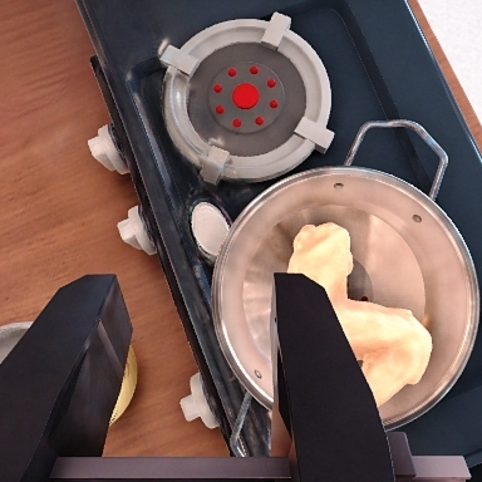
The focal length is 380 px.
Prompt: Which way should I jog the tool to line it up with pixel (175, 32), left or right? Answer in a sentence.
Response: That's left.

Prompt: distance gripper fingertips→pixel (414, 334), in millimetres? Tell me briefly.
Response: approx 85 mm

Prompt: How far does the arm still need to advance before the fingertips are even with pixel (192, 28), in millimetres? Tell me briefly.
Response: Something like 152 mm.

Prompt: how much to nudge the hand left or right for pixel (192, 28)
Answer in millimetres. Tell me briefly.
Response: 14 mm to the left or so.

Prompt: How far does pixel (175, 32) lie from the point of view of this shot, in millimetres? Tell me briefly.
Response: Somewhere near 191 mm.

